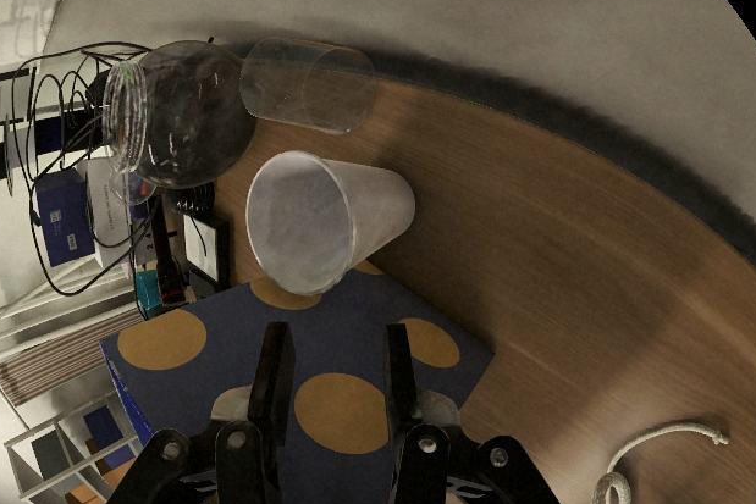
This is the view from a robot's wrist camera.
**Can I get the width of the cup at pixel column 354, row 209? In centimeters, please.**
I'd estimate 10.2cm.

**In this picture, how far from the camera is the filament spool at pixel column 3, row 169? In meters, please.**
Its depth is about 0.403m.

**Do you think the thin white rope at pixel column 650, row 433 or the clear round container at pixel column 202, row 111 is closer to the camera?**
It's the thin white rope.

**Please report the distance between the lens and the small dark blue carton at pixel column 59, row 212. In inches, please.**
It's 16.4in away.

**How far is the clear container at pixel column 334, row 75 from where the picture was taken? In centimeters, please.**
Depth: 20.4cm.

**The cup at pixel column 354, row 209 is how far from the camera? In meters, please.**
Close to 0.174m.

